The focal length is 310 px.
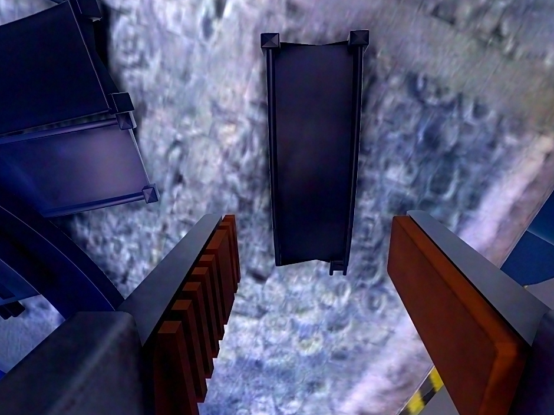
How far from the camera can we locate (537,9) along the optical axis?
0.208 ft

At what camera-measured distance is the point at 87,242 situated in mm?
88

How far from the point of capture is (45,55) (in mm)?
66

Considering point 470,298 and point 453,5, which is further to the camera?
point 453,5

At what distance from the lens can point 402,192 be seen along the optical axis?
0.255 feet

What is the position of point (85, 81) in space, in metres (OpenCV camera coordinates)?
(-0.039, -0.025, 0.066)

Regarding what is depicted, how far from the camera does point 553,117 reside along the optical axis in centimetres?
7.0

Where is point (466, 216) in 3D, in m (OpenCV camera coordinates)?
(0.049, 0.002, 0.079)

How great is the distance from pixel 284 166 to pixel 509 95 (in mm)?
52

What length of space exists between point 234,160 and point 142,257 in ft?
0.13

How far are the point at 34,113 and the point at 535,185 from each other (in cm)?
11.7

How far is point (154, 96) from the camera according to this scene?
7.4 cm

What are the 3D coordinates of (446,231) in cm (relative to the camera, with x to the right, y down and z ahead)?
(3.1, 0.5, 5.6)

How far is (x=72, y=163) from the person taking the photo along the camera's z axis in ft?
0.25

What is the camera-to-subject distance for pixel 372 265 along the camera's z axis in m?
0.09

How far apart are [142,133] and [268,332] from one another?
66 mm

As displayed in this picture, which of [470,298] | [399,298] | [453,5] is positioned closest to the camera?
[470,298]

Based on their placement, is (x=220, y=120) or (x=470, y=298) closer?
(x=470, y=298)

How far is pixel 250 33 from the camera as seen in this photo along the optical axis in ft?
0.22

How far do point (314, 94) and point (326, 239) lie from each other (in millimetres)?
35

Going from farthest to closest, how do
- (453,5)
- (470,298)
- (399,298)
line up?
(399,298), (453,5), (470,298)

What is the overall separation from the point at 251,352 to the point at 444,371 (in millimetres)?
68

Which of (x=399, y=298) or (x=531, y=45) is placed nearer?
(x=531, y=45)
